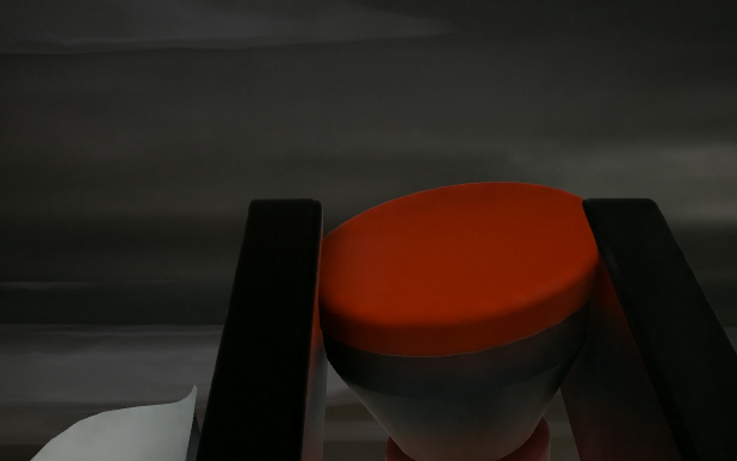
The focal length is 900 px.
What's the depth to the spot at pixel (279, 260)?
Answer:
Around 74 mm
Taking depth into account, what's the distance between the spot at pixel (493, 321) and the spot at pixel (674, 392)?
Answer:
Around 16 mm
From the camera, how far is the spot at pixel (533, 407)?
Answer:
Around 85 mm
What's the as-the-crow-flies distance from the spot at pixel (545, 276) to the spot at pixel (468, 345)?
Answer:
Around 9 mm
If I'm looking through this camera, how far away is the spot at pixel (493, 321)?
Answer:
Around 73 mm
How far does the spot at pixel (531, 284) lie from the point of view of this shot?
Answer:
Around 74 mm
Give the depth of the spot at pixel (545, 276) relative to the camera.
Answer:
Around 75 mm
